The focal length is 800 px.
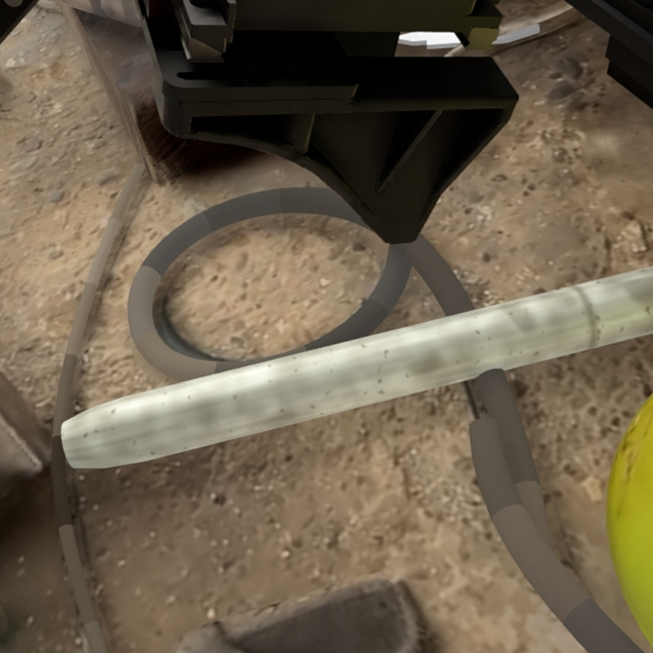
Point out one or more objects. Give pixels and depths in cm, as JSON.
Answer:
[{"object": "thin grey cable", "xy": [84, 599], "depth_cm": 35.6}, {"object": "pale green-white pipe", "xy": [153, 420], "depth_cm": 37.6}, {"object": "dark grey cable", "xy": [289, 201], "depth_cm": 46.9}]

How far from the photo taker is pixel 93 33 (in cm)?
48.9

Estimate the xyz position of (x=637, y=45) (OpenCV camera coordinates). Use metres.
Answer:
(0.178, -0.161, 0.460)

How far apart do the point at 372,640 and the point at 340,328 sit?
0.16 m

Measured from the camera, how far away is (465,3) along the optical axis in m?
0.21

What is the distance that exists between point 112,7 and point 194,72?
315mm

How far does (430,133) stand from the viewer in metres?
0.25

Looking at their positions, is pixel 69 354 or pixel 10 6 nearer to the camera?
pixel 10 6

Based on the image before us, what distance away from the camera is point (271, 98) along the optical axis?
0.658 ft

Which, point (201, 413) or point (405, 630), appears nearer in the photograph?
point (405, 630)

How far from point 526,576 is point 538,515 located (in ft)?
0.11

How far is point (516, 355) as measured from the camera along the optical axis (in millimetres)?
389

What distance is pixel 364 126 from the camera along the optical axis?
241mm

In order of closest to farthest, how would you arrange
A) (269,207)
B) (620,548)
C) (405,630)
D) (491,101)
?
(491,101) < (620,548) < (405,630) < (269,207)

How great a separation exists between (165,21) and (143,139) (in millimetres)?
281

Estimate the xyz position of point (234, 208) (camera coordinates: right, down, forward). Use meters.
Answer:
(-0.054, -0.069, 0.472)

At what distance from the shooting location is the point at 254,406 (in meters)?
0.38

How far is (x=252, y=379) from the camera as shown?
1.254 feet
